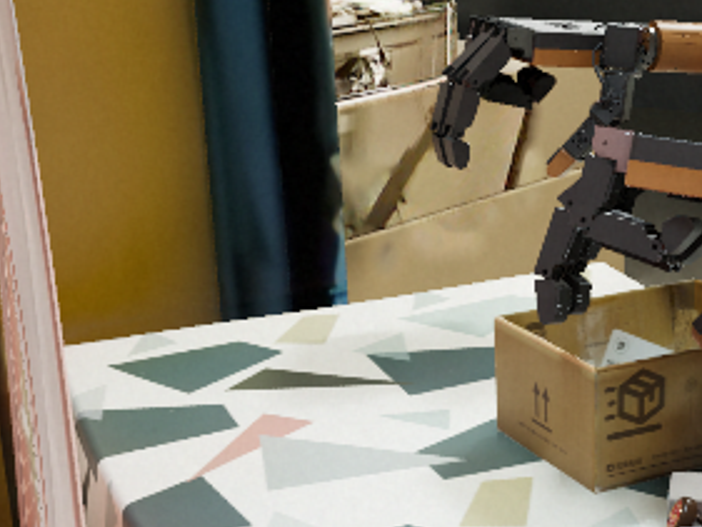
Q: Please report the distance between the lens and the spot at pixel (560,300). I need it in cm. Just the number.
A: 104.3
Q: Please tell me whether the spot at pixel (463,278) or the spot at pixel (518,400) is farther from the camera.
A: spot at pixel (463,278)
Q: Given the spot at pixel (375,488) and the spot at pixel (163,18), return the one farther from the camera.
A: spot at pixel (163,18)
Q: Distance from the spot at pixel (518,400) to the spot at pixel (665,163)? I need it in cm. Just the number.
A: 31.4
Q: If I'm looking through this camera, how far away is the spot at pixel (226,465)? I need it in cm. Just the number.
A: 119.6
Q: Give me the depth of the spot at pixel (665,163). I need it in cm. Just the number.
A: 92.9
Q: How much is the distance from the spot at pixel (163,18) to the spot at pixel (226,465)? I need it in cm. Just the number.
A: 67.5
